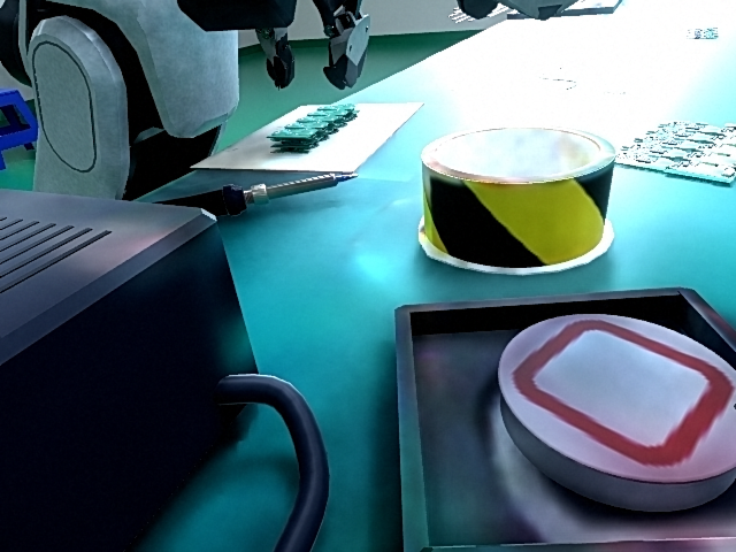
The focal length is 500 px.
In camera coordinates, the green circuit board panel at (x=317, y=124) has a depth of 42.1 cm.
The hazard tape roll at (x=478, y=222) appears at a camera distance of 21.6 cm.
The white work mat at (x=372, y=133) is farther from the camera than the black handled soldering iron at (x=225, y=204) by 13.5 cm.
